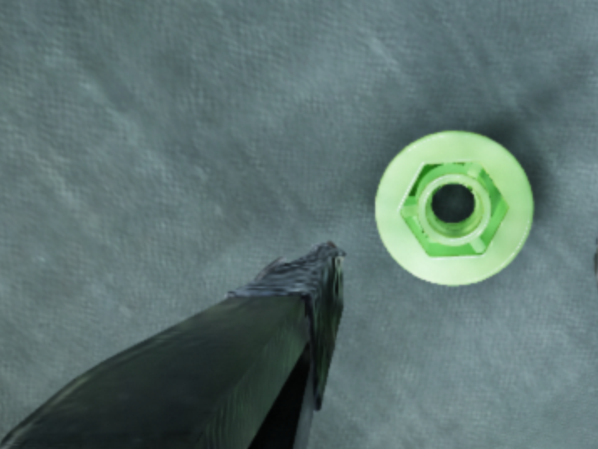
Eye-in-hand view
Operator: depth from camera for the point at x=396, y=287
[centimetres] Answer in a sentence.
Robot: The camera sees the point at x=396, y=287 at a depth of 18 cm.
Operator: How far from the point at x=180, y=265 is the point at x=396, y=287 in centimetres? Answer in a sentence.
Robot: The segment joining the point at x=396, y=287 and the point at x=180, y=265 has a length of 5 cm.
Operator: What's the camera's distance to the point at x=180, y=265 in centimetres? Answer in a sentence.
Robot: The distance between the camera and the point at x=180, y=265 comes out to 19 cm.
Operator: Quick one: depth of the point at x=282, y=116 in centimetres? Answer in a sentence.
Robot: The depth at the point at x=282, y=116 is 18 cm.
